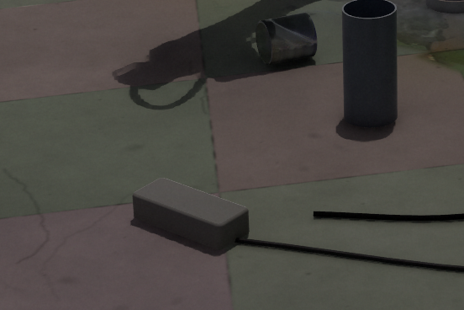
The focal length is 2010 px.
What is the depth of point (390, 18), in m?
2.198
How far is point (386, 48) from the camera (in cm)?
220.8
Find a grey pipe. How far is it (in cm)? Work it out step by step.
Pixel: (379, 67)
Edges: (343, 63), (396, 62)
Size in the image = √((396 - 343)² + (63 - 62)²) = 53 px
Real size ≈ 5.9 cm
Distance from the camera = focal length · real size / size in the image = 2010 · 5.9 / 53 = 223.8 cm
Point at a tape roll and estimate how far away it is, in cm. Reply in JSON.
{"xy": [433, 4], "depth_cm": 253.3}
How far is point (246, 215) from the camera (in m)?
2.033
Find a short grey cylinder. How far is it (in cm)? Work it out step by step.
Pixel: (271, 47)
Edges: (282, 16), (290, 60)
Size in the image = √((290 - 282)² + (60 - 16)²) = 45 px
Real size ≈ 5.3 cm
Distance from the camera = focal length · real size / size in the image = 2010 · 5.3 / 45 = 236.7 cm
